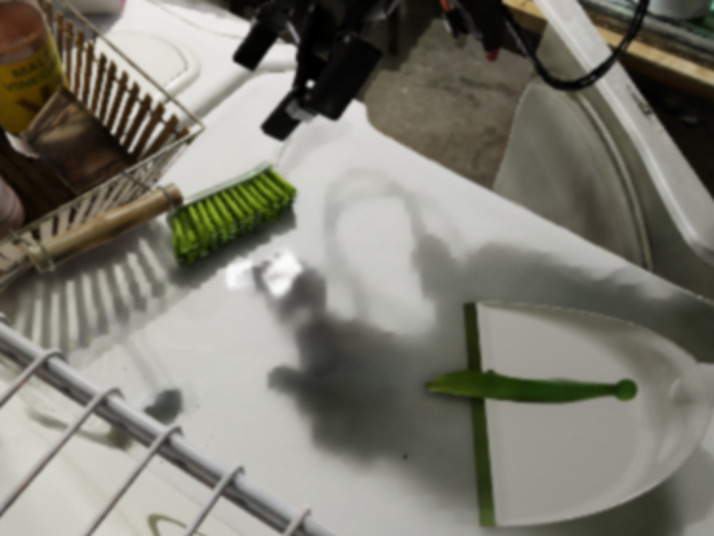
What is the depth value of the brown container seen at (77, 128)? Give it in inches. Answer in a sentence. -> I'd say 22.5 inches.
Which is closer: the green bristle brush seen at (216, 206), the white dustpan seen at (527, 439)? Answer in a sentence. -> The closer one is the white dustpan.
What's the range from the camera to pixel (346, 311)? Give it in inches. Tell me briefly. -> 23.9 inches from the camera.
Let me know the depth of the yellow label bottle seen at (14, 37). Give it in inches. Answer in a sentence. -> Its depth is about 21.4 inches.
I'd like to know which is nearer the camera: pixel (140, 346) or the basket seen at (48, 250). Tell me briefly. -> the basket seen at (48, 250)
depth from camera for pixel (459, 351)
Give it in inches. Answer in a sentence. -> It's 23.3 inches away.
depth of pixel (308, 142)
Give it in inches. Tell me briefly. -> 28.7 inches.
